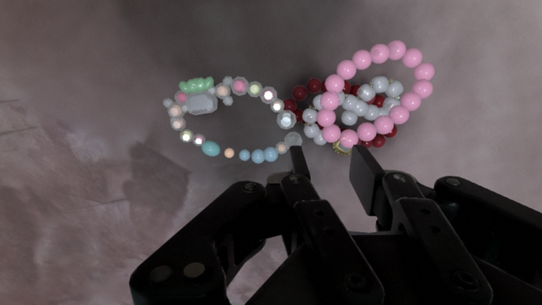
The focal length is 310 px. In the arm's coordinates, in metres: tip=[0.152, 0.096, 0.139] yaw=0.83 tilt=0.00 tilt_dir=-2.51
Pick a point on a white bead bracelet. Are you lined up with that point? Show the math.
White bead bracelet: pixel (377, 84)
Spot straight below the gripper: (315, 135)
Offset right in the image ≈ 0.038 m
Offset up in the image ≈ 0.034 m
Image right, in the arm's axes = (cos(yaw), sin(yaw)) = (cos(0.83), sin(0.83)) = (0.675, 0.738)
Image up, in the arm's axes = (-sin(yaw), cos(yaw)) = (-0.738, 0.675)
Move = offset right × image right + offset up × image up = 0.038 × (0.675, 0.738) + 0.034 × (-0.738, 0.675) = (0.001, 0.051) m
Target = tip + move = (0.152, 0.096) + (0.001, 0.051) = (0.153, 0.147) m
Length of the move = √(0.001² + 0.051²) = 0.051 m
Lined up (within 0.02 m)? 0.051 ≥ 0.02, so no
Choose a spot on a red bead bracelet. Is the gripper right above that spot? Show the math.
Red bead bracelet: pixel (315, 84)
Spot straight below the gripper: (315, 135)
Offset right in the image ≈ -0.001 m
Offset up in the image ≈ 0.033 m
Image right, in the arm's axes = (cos(yaw), sin(yaw)) = (cos(0.83), sin(0.83)) = (0.675, 0.738)
Image up, in the arm's axes = (-sin(yaw), cos(yaw)) = (-0.738, 0.675)
Move = offset right × image right + offset up × image up = -0.001 × (0.675, 0.738) + 0.033 × (-0.738, 0.675) = (-0.025, 0.022) m
Target = tip + move = (0.152, 0.096) + (-0.025, 0.022) = (0.127, 0.118) m
Length of the move = √((-0.025)² + 0.022²) = 0.033 m
Lined up (within 0.02 m)? 0.033 ≥ 0.02, so no
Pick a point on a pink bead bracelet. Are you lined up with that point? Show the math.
Pink bead bracelet: pixel (399, 114)
Spot straight below the gripper: (315, 135)
Offset right in the image ≈ 0.050 m
Offset up in the image ≈ 0.018 m
Image right, in the arm's axes = (cos(yaw), sin(yaw)) = (cos(0.83), sin(0.83)) = (0.675, 0.738)
Image up, in the arm's axes = (-sin(yaw), cos(yaw)) = (-0.738, 0.675)
Move = offset right × image right + offset up × image up = 0.050 × (0.675, 0.738) + 0.018 × (-0.738, 0.675) = (0.020, 0.049) m
Target = tip + move = (0.152, 0.096) + (0.020, 0.049) = (0.172, 0.145) m
Length of the move = √(0.020² + 0.049²) = 0.053 m
Lined up (within 0.02 m)? 0.053 ≥ 0.02, so no
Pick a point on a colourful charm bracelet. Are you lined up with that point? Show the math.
Colourful charm bracelet: pixel (191, 94)
Spot straight below the gripper: (315, 135)
Offset right in the image ≈ -0.081 m
Offset up in the image ≈ 0.026 m
Image right, in the arm's axes = (cos(yaw), sin(yaw)) = (cos(0.83), sin(0.83)) = (0.675, 0.738)
Image up, in the arm's axes = (-sin(yaw), cos(yaw)) = (-0.738, 0.675)
Move = offset right × image right + offset up × image up = -0.081 × (0.675, 0.738) + 0.026 × (-0.738, 0.675) = (-0.074, -0.042) m
Target = tip + move = (0.152, 0.096) + (-0.074, -0.042) = (0.078, 0.054) m
Length of the move = √((-0.074)² + (-0.042)²) = 0.085 m
Lined up (within 0.02 m)? 0.085 ≥ 0.02, so no
